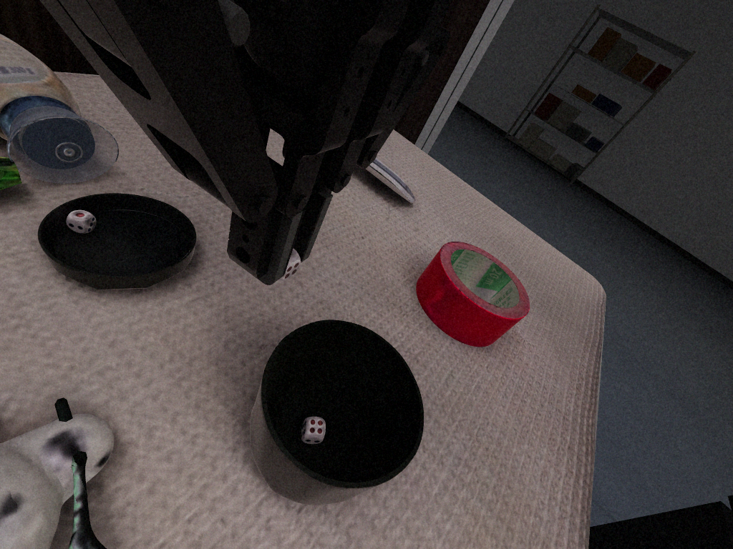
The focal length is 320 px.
Check whether the red tape roll measures more than 0.2 m from side to side.
A) Yes B) No
B
Any idea how far the red tape roll located at x=456, y=283 is from the black container located at x=123, y=234?
A) 0.122 m B) 0.255 m C) 0.531 m D) 1.105 m
B
Of the black cup and the black container located at x=123, y=234, which is a longer way from the camera?
A) the black container B) the black cup
A
